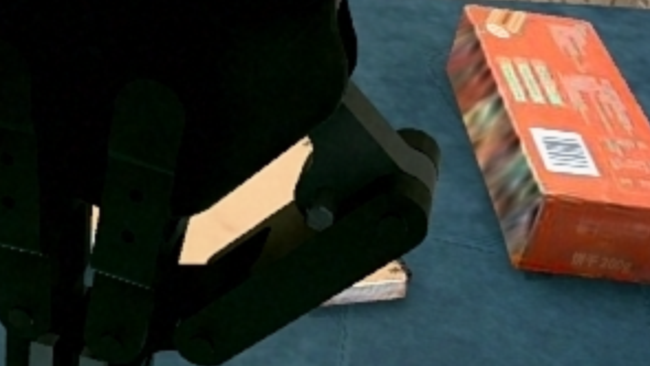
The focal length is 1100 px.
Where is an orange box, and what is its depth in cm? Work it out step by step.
Location: (567, 133)
Edges: (482, 173), (645, 118)
Size in pixels = sqrt((645 - 482)^2 + (173 - 118)^2) = 172 px
Real size ≈ 9.9 cm
Depth = focal length * real size / size in pixels = 1100 * 9.9 / 172 = 63.3 cm
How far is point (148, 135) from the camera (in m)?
0.18
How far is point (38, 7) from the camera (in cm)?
18.2
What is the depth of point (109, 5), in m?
0.18
